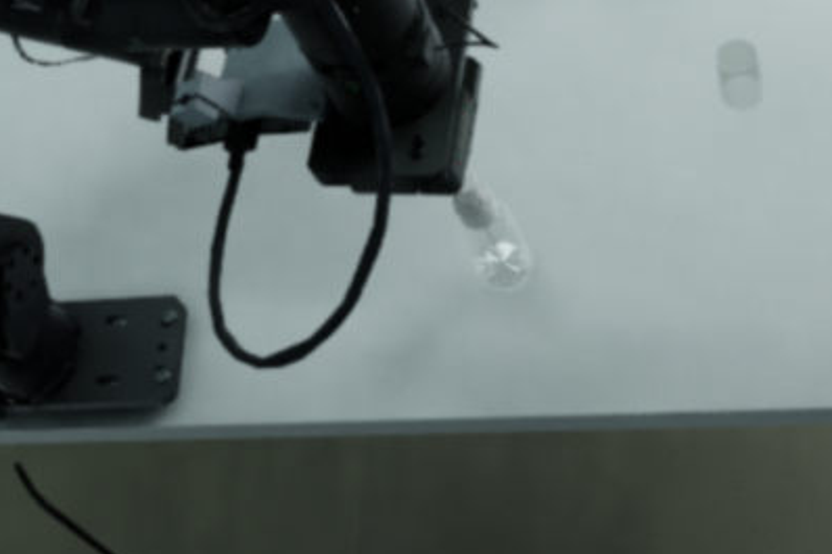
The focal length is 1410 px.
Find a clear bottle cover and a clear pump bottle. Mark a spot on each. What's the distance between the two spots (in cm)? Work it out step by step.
Clear bottle cover: pixel (743, 67), depth ≈ 79.5 cm
Clear pump bottle: pixel (486, 231), depth ≈ 76.8 cm
Difference in the image plane ≈ 17.5 cm
Depth difference = 79.5 - 76.8 = 2.7 cm
Distance = √(difference in the image plane² + depth difference²) = √(17.5² + 2.7²) = 17.7 cm
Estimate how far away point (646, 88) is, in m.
0.857
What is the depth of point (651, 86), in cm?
85.6
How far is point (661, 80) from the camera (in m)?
0.856
